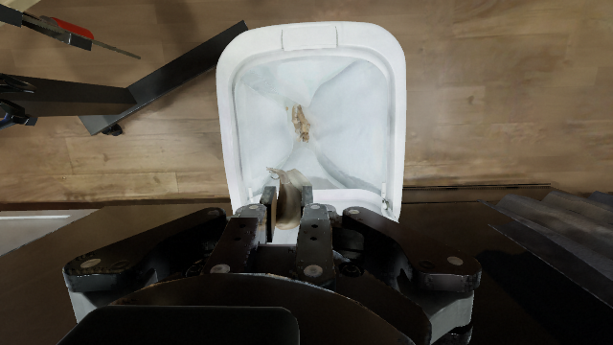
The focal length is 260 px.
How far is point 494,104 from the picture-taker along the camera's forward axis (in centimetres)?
98.2

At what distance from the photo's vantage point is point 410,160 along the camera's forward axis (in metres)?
1.036

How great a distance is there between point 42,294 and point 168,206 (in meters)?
0.475

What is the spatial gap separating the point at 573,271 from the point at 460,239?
202 millimetres

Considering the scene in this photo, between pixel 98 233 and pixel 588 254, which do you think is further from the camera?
pixel 98 233

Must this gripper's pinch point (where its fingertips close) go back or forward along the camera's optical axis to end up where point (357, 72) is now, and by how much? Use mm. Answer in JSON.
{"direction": "forward", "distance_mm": 367}

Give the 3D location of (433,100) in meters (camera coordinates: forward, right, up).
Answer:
(0.982, 0.471, 0.268)

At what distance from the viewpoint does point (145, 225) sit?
817 millimetres

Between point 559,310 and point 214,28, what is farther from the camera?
point 214,28

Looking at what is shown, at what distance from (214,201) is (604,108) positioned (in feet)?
5.015

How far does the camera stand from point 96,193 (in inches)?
42.96

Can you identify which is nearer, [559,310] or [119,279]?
[119,279]

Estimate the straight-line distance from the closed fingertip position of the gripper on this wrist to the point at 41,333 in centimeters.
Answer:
53.8

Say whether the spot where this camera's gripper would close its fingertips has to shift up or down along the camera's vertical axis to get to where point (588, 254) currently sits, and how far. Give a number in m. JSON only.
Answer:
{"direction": "down", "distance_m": 0.104}

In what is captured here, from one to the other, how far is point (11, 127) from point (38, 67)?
0.902ft

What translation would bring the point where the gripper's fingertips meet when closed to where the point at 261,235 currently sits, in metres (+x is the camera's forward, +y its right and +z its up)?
(-0.066, -0.008, -0.008)

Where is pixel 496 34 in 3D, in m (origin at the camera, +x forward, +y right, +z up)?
(0.928, 0.666, 0.482)

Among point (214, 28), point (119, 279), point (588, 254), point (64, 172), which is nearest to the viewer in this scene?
point (119, 279)

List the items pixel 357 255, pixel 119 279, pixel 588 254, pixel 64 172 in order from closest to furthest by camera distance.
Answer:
pixel 119 279 < pixel 357 255 < pixel 588 254 < pixel 64 172

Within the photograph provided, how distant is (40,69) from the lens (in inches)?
38.70

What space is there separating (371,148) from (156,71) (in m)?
0.778

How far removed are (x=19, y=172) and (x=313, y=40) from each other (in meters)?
1.366

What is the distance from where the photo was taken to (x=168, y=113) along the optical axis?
1.012 m

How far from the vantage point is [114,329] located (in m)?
0.027

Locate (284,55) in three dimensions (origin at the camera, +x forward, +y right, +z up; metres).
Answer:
(0.431, -0.035, 0.191)

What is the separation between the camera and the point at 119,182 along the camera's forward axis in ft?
3.540

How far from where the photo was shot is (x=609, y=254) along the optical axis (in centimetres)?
41.4
